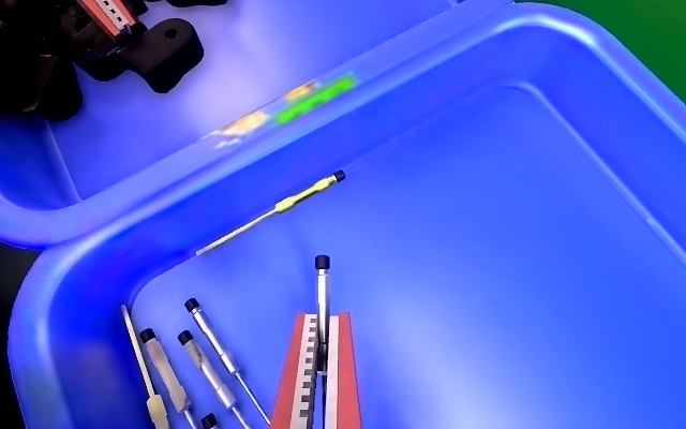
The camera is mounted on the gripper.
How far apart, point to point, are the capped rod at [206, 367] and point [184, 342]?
1.6 cm
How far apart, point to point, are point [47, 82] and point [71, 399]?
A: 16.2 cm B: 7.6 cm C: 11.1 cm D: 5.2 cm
A
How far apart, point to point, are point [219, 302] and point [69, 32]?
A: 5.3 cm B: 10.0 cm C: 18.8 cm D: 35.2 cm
C
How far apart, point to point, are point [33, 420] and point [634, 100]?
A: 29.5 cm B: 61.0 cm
A
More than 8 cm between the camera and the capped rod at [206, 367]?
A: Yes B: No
A
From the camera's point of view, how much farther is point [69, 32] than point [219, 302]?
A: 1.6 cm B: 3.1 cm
B
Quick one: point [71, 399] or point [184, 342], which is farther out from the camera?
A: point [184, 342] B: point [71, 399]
A
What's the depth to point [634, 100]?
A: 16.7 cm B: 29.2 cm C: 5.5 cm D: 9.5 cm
A
